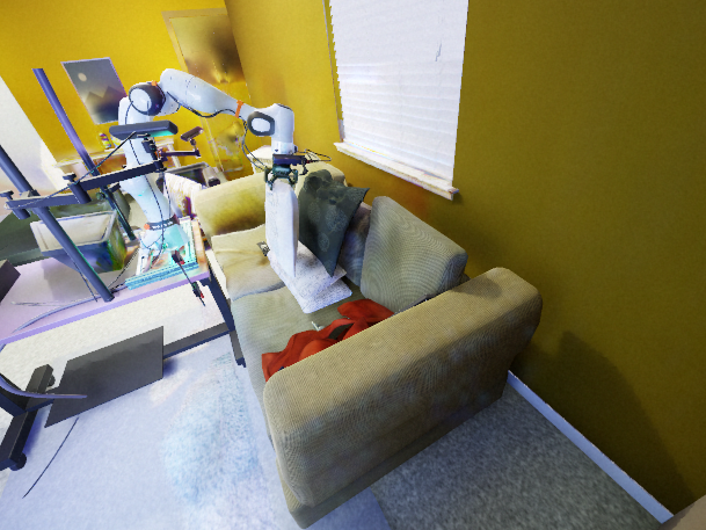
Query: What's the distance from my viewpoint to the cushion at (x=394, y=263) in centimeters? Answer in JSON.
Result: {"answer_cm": 121.1}
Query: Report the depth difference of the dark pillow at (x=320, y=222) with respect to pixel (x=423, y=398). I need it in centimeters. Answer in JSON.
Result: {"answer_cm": 53.4}
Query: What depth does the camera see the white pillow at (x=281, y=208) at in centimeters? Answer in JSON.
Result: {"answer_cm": 125.1}
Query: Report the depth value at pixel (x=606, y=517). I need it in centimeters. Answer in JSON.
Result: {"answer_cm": 106.5}
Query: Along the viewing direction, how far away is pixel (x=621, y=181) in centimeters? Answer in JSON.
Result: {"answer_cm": 80.8}
